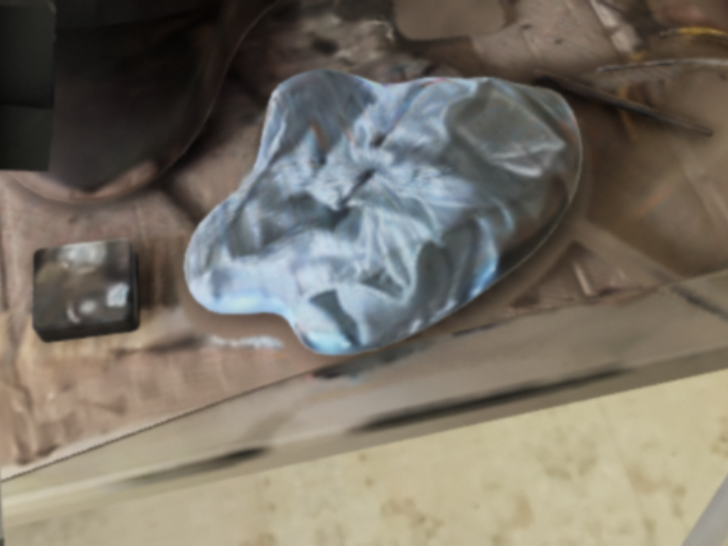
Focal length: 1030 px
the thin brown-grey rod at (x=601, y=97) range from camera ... 55.3 cm.
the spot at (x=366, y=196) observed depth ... 49.2 cm.
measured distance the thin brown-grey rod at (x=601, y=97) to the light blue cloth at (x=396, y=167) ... 13.0 cm.
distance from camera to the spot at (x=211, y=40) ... 54.8 cm.
